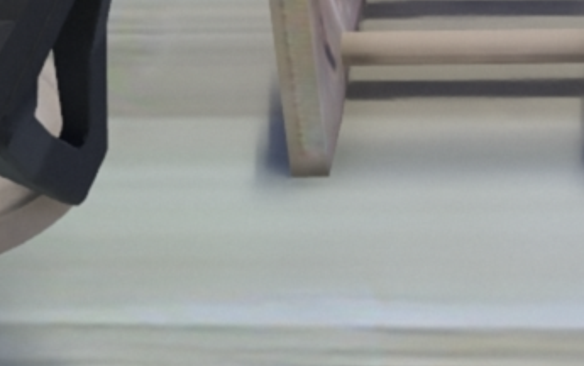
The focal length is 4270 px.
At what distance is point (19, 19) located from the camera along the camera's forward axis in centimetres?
75.8

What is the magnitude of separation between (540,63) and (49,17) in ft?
0.77

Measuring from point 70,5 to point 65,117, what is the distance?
58 mm

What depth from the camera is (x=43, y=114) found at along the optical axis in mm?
853

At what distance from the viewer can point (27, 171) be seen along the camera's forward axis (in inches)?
31.27

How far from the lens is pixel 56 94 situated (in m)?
0.86

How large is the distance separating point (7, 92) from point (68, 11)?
22mm

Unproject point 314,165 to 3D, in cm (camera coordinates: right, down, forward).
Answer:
(0.5, -0.4, 96.0)

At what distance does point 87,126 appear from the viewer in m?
0.82

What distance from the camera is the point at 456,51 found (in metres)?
0.98

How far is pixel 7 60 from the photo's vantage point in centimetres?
75.7

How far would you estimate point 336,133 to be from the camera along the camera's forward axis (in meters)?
0.97

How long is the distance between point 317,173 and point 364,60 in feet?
0.11

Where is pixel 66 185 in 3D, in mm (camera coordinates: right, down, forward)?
(-43, 0, 822)

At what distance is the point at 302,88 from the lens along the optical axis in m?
0.95

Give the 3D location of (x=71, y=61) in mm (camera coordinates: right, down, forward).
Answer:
(-42, -23, 816)
